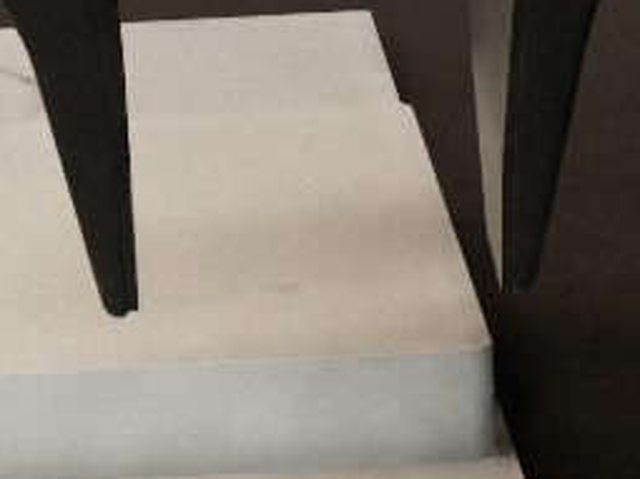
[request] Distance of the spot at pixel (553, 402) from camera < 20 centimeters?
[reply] no
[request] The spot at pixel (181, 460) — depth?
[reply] 36.0 centimeters
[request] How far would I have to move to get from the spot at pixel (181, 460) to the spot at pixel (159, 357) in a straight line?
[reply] 1.2 centimeters
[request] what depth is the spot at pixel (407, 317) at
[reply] 36.9 centimeters
